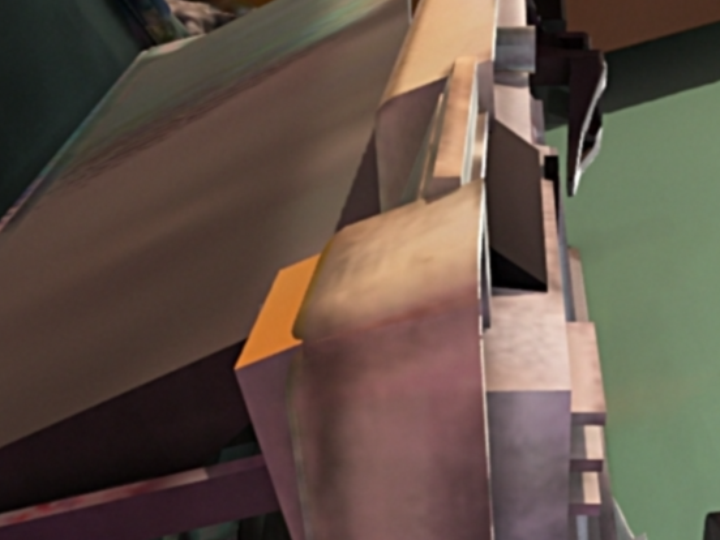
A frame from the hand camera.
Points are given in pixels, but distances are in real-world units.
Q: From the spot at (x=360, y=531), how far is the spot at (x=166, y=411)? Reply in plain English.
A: The distance separating the spot at (x=360, y=531) and the spot at (x=166, y=411) is roughly 84mm.
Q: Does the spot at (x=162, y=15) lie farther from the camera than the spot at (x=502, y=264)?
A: Yes.
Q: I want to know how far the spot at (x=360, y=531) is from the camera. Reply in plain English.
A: Relative to the camera, the spot at (x=360, y=531) sits at a depth of 80mm.
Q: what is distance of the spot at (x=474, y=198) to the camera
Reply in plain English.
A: From where the picture was taken, the spot at (x=474, y=198) is about 81mm away.
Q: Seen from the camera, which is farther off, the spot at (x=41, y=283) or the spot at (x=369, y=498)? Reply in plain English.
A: Measured from the camera, the farther of the spot at (x=41, y=283) and the spot at (x=369, y=498) is the spot at (x=41, y=283).
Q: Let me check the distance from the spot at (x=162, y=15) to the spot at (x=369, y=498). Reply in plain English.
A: The spot at (x=162, y=15) and the spot at (x=369, y=498) sit about 440mm from each other.
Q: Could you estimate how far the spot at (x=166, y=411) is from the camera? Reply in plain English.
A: Seen from the camera, the spot at (x=166, y=411) lies at a depth of 158mm.
